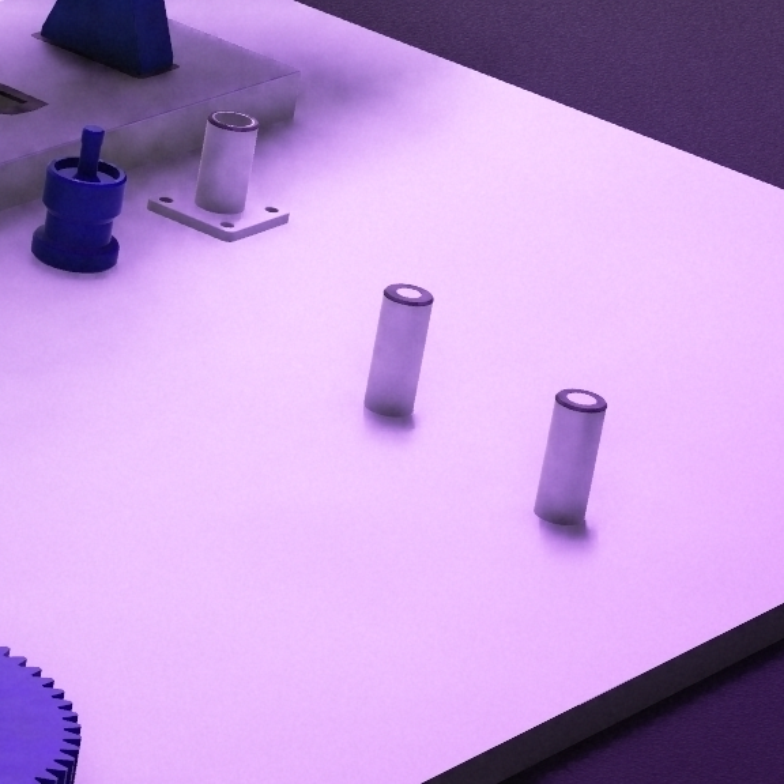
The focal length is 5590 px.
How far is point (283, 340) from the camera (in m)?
0.863
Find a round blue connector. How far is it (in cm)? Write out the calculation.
Location: (82, 226)
Edge pixels: (71, 272), (95, 125)
Size in pixels = √((95 − 71)² + (272 − 125)²) = 149 px
Physical size ≈ 2.3 cm
Depth = focal length × physical size ÷ size in pixels = 5590 × 2.3 ÷ 149 = 86.3 cm
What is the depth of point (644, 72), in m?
1.034
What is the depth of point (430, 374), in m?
0.860
